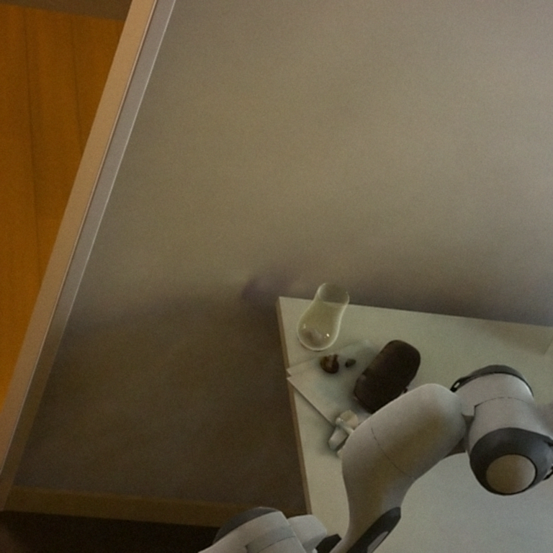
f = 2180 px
> Depth estimate for the clamp holder near x=348, y=420, please. Roughly is fine. Write numbers in words.
three hundred sixty-four centimetres
> Estimate the distance between the camera and the paper sheet near x=361, y=343. Roughly is fine. Write numbers in words.
three hundred seventy-eight centimetres
> how far apart the paper sheet near x=361, y=343 and the clear glass container near x=320, y=311
Roughly is fine. Write numbers in words.
fifteen centimetres
> distance from camera to the clear glass container near x=320, y=311? Roughly is fine. Write numbers in words.
three hundred sixty-seven centimetres
